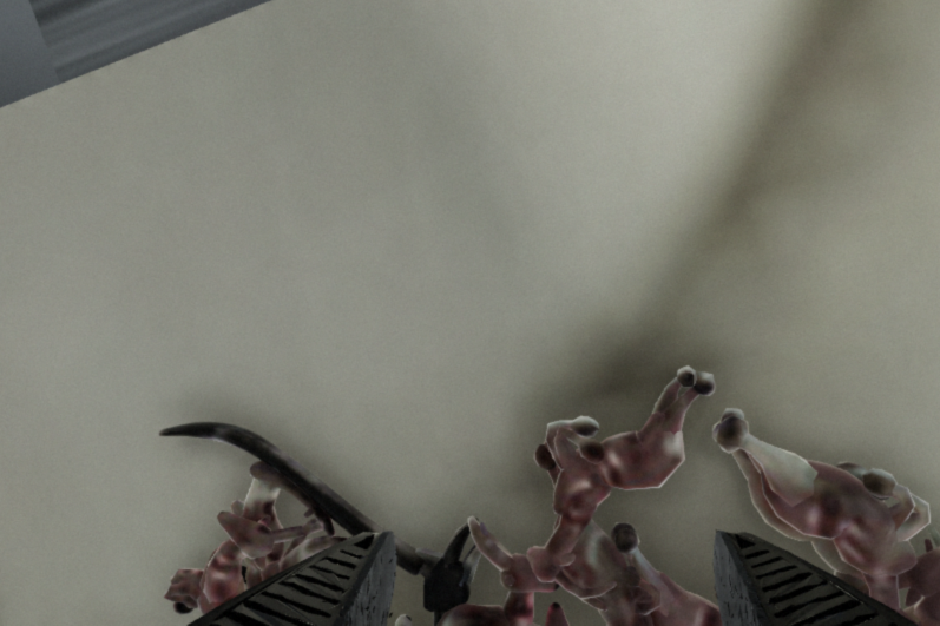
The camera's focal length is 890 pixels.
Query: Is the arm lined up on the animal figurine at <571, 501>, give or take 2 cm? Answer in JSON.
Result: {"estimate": true}
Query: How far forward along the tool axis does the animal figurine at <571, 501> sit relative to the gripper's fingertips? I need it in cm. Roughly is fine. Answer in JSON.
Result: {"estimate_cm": 2}
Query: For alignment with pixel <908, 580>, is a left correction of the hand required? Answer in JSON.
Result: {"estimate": false}
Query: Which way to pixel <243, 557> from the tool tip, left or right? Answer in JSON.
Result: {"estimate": "left"}
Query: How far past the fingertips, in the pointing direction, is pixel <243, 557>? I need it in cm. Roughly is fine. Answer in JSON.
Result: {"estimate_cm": 3}
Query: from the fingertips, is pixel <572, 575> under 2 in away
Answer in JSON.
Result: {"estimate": true}
